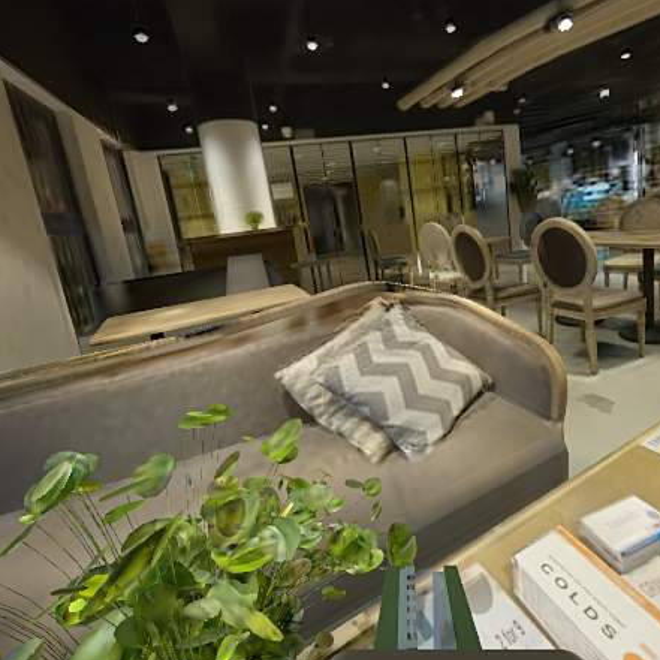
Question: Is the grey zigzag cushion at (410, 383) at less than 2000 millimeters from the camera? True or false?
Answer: true

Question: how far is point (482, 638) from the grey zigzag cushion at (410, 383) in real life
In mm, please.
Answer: ~772 millimeters

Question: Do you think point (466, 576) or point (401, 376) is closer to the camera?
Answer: point (466, 576)

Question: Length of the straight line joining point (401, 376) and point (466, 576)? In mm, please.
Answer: ~718 millimeters

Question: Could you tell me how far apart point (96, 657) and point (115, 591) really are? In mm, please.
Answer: ~74 millimeters

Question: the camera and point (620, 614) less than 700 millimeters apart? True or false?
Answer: true

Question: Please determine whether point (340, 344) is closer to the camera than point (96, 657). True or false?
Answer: false

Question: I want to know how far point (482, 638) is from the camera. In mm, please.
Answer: ~411 millimeters

